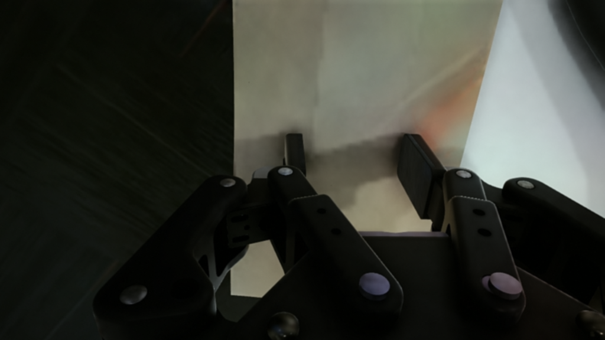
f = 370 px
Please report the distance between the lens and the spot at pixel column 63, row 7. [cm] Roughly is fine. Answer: 79cm
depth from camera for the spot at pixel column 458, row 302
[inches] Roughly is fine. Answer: 3in
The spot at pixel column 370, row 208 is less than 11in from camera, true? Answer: yes
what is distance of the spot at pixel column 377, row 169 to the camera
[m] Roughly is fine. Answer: 0.18m
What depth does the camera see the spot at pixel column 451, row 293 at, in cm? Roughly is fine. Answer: 8cm
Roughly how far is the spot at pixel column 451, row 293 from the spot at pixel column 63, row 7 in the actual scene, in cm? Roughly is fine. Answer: 97cm
